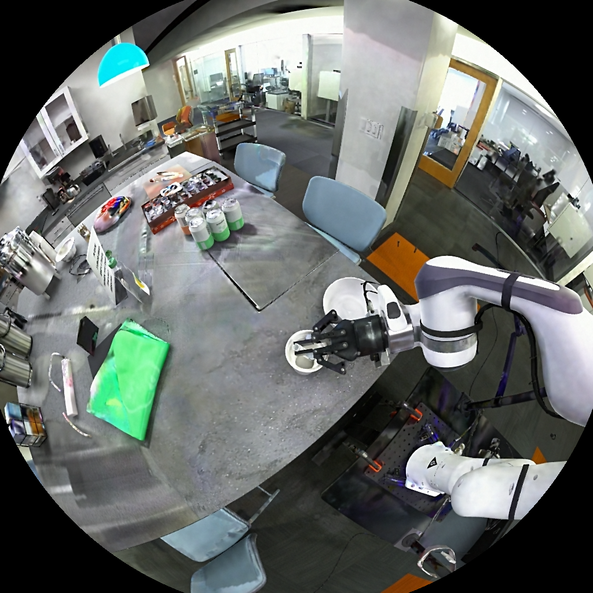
1. Please report the distance between the lens and the steel coffee urn located at column 51, row 267. Reply in plain English.
It's about 24.7 inches away.
2. Is point column 161, row 313 nearer than 18 inches to the camera or not? Yes or no?
No.
3. Estimate how far from the lens point column 158, row 363 is. Reply in plain English.
I'd say 21.1 inches.
4. If you stretched a string from point column 383, row 192 straight to the green can located at column 200, row 227, how long would it be? Reply in plain English.
The distance is about 57.8 inches.
